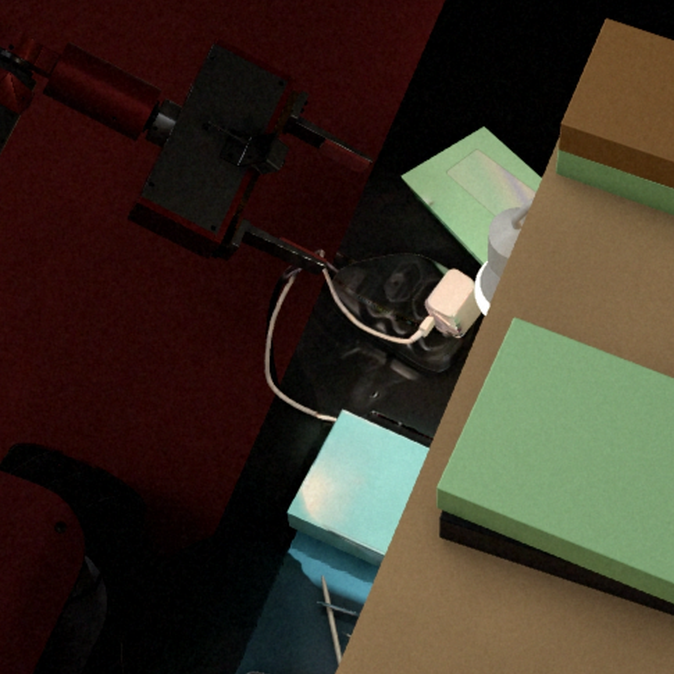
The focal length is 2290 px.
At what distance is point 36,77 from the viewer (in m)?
2.910

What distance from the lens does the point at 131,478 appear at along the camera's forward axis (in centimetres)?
268.1

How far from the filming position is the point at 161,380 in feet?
8.962

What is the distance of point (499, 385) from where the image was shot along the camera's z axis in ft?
3.763

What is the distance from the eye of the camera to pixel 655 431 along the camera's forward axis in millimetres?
1134

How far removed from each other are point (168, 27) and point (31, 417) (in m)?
0.557

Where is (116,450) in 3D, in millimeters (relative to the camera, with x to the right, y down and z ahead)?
(-260, 134, 2696)

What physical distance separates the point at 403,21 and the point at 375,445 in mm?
1190

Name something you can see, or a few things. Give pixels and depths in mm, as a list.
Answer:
- green black box (569, 475): 1126 mm
- white charger (449, 300): 1830 mm

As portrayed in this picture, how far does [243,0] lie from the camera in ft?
9.666

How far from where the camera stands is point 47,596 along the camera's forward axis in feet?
7.483

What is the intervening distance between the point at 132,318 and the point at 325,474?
0.973m

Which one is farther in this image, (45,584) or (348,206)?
(348,206)

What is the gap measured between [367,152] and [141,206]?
107.0 cm

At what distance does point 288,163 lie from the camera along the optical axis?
2846mm

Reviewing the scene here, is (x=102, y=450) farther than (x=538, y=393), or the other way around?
(x=102, y=450)

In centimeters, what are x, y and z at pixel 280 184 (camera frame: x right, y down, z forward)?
(-7.0, -18.9, 283.5)
